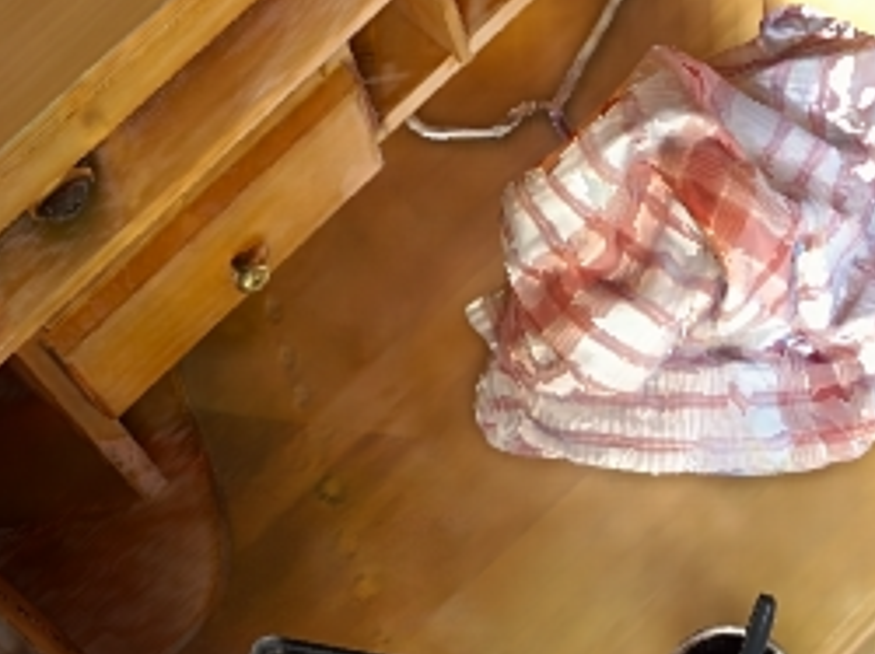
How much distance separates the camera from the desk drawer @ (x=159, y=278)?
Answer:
About 112.7 cm.
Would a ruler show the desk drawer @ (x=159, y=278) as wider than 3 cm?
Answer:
Yes.
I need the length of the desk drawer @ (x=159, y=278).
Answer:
About 20.3 cm.
